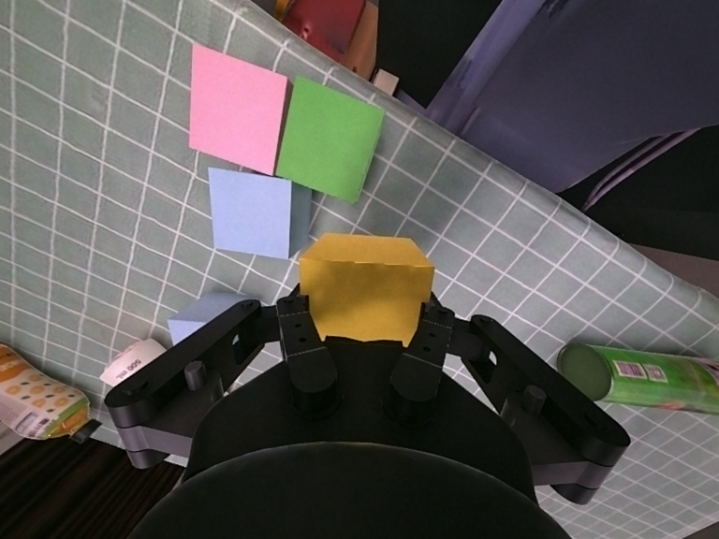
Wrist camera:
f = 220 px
Tell me the distance from the camera to the orange drink bottle near (63, 406).
A. 6.3 inches
B. 13.2 inches
C. 3.0 inches
-> B
The spot at (647, 538) — depth?
A. 4.6 inches
B. 17.8 inches
C. 9.1 inches
-> B
Please estimate how far the orange drink bottle near (63, 406) lies from the pink cube near (240, 121).
A. 48.2 inches
B. 31.2 inches
C. 20.2 inches
-> C
